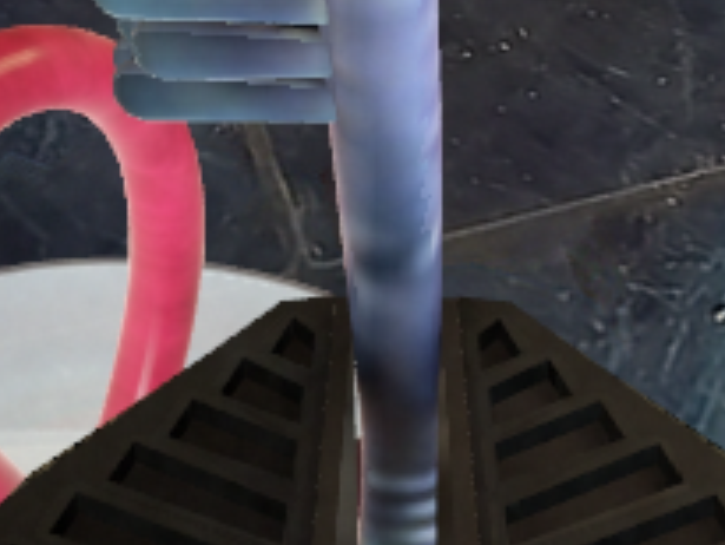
the spot at (164, 157) z-depth (mm): 189
the spot at (433, 468) z-depth (mm): 111
the spot at (412, 415) z-depth (mm): 104
the spot at (702, 518) z-depth (mm): 84
the spot at (167, 242) z-depth (mm): 202
the spot at (479, 539) z-depth (mm): 81
the spot at (256, 44) depth estimate (mm): 76
